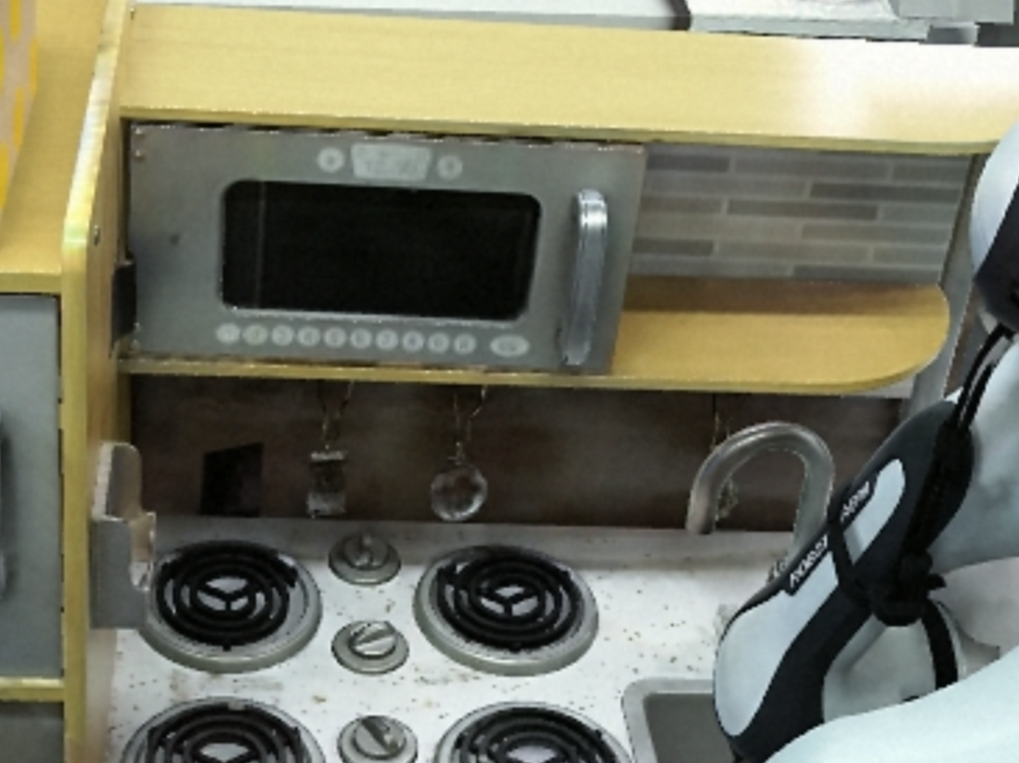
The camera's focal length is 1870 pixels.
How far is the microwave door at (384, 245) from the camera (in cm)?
114.9
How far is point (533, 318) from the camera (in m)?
1.178
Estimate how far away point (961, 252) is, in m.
1.320
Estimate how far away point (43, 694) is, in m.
1.010
